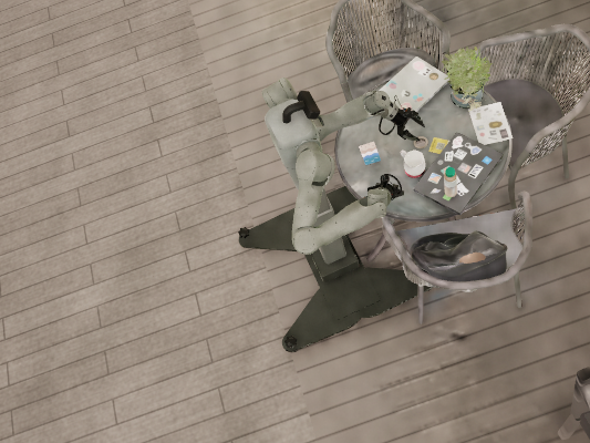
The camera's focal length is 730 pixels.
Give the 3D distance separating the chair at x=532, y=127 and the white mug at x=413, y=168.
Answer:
approx. 2.7 feet
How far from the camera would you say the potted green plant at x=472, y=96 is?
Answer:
approx. 10.8 feet
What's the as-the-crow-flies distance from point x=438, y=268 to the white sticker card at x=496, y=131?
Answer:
approx. 2.6 feet
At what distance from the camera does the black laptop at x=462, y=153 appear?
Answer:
approx. 10.6 feet
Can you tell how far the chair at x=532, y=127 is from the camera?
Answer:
approx. 11.8 feet
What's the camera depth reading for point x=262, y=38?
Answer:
approx. 15.8 feet
